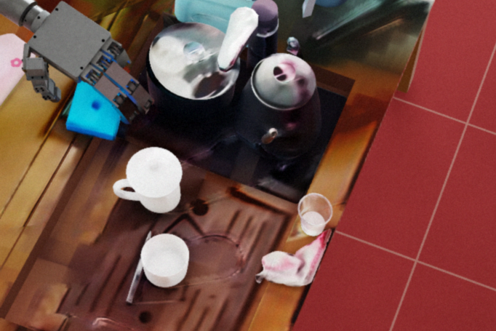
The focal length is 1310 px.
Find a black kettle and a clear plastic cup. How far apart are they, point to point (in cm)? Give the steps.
Black kettle: at (285, 143), depth ≈ 227.2 cm
Clear plastic cup: at (311, 218), depth ≈ 221.3 cm
Gap across the image ≈ 13.6 cm
Depth gap = 227.2 − 221.3 = 5.9 cm
Distance = √(gap across the image² + depth gap²) = √(13.6² + 5.9²) = 14.8 cm
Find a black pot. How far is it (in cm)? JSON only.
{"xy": [190, 44], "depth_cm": 226.5}
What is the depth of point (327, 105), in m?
2.38
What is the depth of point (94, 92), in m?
2.28
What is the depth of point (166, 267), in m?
2.20
